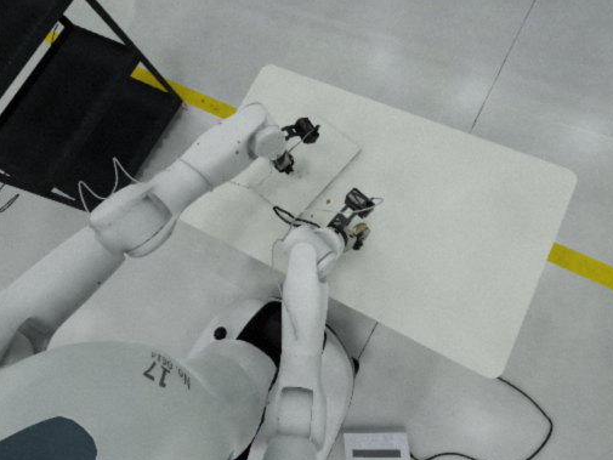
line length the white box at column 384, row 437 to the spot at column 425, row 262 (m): 0.83
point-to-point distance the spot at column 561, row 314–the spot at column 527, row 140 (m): 0.80
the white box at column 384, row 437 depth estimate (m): 1.21
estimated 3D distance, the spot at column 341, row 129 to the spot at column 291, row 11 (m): 1.39
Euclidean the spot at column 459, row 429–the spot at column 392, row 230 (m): 0.96
